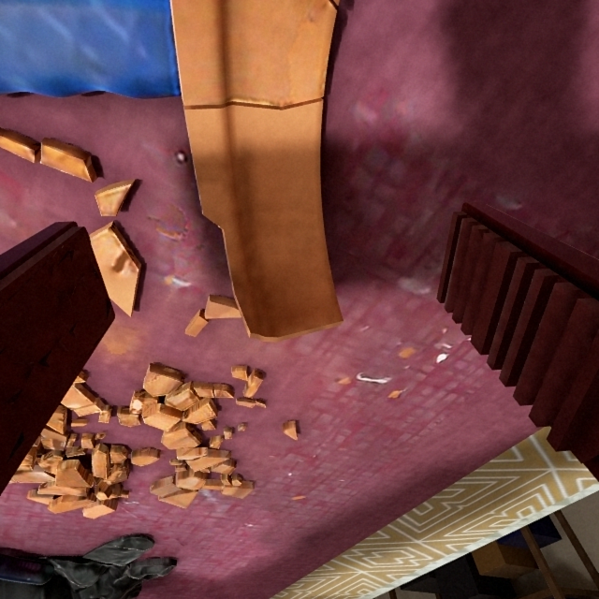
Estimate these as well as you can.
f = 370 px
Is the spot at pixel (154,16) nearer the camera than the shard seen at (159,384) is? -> Yes.
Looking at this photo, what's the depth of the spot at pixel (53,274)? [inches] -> Roughly 2.3 inches.
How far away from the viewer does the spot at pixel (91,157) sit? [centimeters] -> Roughly 10.1 centimeters.
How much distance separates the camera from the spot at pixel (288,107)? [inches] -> Roughly 3.6 inches.
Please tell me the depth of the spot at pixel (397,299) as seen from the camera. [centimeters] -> Roughly 14.3 centimeters.
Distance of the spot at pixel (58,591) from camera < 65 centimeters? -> Yes.
